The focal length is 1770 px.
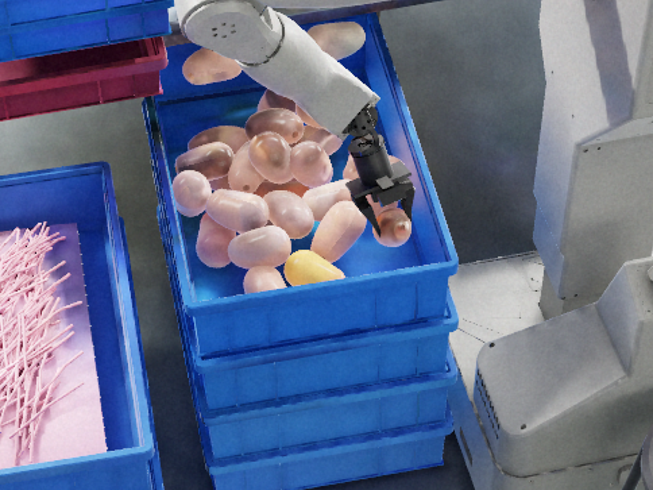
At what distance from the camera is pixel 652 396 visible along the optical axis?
2.981 meters

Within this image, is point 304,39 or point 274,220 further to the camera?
point 274,220

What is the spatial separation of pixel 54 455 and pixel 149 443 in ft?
0.601

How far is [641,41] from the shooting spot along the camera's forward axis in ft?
8.015

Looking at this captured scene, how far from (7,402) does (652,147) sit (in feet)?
3.678

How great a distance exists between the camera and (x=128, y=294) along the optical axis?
2935 mm

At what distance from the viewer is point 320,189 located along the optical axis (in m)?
3.113

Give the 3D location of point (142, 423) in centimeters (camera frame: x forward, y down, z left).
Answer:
(276.2, 27.8, 28.8)

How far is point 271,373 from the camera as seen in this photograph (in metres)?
3.047

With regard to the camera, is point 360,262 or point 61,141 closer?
point 360,262

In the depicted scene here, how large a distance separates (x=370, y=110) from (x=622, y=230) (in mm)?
490

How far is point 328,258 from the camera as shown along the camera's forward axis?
3072 millimetres

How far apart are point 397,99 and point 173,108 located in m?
0.470

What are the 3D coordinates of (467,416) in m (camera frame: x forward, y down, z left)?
(3.226, 0.312, -0.256)

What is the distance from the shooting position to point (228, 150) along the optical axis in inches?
124.17

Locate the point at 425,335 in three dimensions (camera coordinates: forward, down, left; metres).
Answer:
(3.034, 0.155, -0.170)

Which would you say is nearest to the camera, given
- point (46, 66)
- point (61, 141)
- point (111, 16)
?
point (111, 16)

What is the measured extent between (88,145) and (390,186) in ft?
4.187

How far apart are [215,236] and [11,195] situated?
1.238 feet

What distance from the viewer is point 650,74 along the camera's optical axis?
98.09 inches

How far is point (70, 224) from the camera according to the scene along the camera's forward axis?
124.87 inches

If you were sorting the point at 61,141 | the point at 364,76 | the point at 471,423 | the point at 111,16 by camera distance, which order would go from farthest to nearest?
1. the point at 61,141
2. the point at 364,76
3. the point at 471,423
4. the point at 111,16

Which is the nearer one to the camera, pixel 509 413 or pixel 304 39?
pixel 304 39
